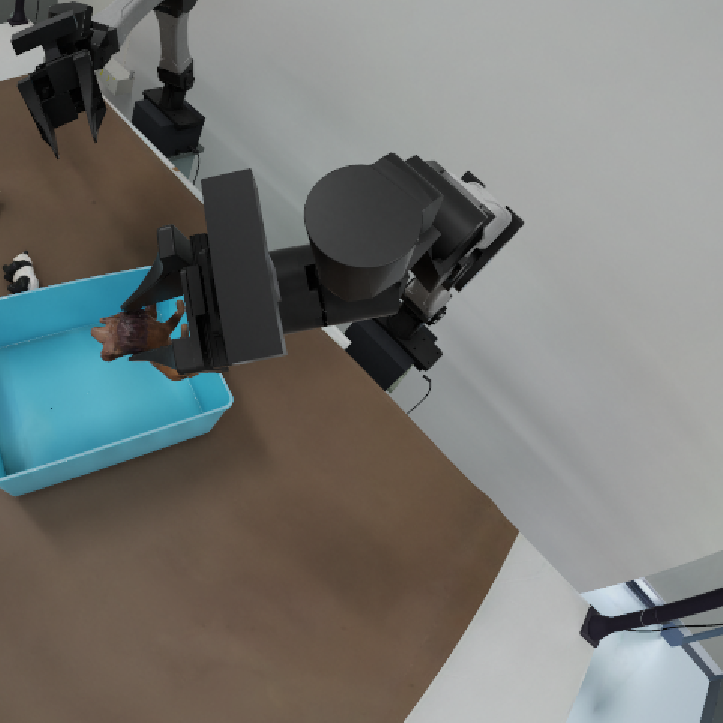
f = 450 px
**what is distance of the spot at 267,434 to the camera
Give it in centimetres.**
66.4

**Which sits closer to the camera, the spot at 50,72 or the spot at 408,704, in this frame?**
spot at 50,72

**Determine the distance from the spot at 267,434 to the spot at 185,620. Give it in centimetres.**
29.8

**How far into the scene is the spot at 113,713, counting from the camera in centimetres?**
36.5

